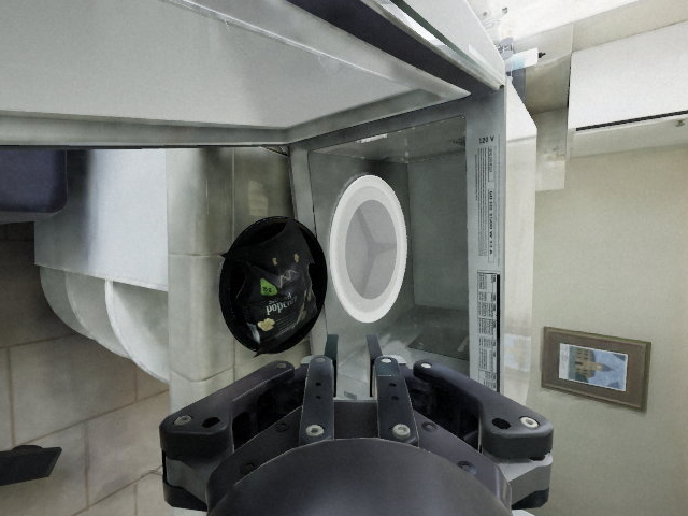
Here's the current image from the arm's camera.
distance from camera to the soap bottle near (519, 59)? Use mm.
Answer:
1407
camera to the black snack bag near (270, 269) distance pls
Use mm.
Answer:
355
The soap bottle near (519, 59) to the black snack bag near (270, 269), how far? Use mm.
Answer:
1679
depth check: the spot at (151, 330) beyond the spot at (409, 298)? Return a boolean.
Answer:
false
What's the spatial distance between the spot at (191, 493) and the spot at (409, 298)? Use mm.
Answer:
670
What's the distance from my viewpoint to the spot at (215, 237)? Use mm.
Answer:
376
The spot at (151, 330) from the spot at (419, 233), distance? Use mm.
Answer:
615
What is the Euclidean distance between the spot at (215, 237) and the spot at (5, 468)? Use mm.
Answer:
1019
